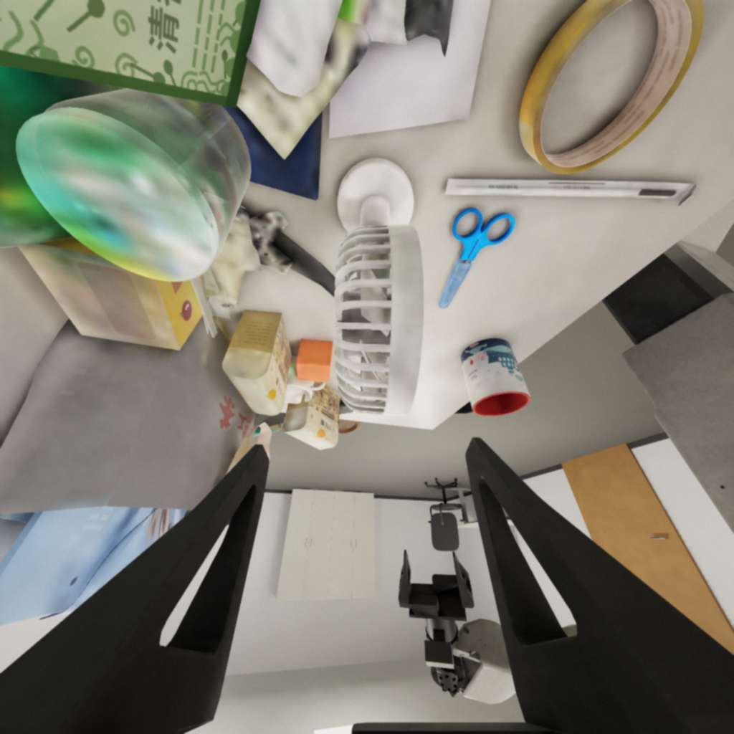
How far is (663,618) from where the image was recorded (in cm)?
5.1

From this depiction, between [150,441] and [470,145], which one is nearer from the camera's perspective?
[470,145]

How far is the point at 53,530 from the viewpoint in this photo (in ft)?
0.714

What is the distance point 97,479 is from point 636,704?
1.007ft

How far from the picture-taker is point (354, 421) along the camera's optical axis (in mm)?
1317

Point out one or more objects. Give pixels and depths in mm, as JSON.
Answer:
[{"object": "white desk fan", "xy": [368, 201], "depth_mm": 226}, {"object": "white sachet", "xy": [282, 45], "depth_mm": 153}, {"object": "cream box", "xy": [252, 354], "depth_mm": 319}, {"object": "yellow tape roll", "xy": [689, 13], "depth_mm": 144}, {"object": "blue scissors", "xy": [473, 239], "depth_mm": 272}, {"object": "white paper wrapped straw", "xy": [683, 194], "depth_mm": 239}]

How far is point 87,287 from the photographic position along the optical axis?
21.3 cm

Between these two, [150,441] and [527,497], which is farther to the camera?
[150,441]

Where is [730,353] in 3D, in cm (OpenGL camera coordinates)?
(53.5, 2.0, -38.6)

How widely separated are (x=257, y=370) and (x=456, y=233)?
263mm

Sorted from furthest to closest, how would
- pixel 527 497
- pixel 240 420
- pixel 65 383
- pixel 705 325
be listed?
pixel 705 325, pixel 240 420, pixel 65 383, pixel 527 497

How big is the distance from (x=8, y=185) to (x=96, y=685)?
0.261 meters

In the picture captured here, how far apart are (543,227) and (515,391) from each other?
0.197 m

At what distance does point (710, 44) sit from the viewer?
0.172 m

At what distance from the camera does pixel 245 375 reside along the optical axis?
30.0cm

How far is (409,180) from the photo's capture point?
23.6cm

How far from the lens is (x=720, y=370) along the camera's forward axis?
0.393 meters

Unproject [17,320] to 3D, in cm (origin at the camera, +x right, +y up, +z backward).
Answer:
(-28.3, 3.7, -21.3)
